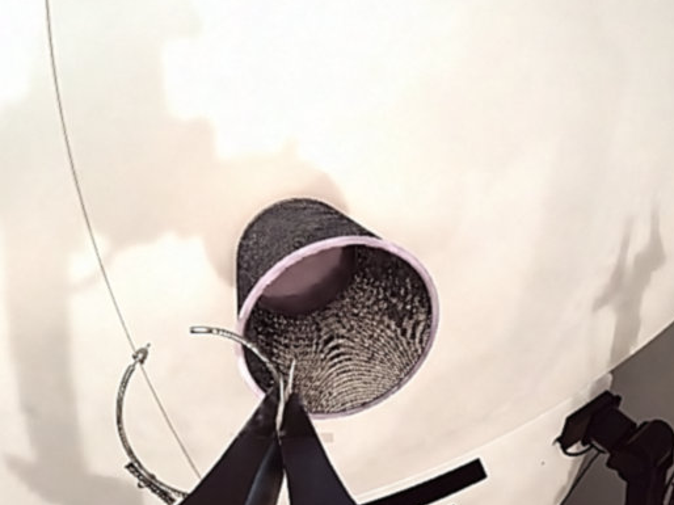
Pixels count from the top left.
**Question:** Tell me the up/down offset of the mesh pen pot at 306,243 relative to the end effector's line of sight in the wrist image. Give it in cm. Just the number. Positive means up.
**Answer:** +2.4

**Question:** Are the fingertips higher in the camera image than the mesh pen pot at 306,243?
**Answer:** no

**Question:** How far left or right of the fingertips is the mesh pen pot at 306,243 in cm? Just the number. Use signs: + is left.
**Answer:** -0.6

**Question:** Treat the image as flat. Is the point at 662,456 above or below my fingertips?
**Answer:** below

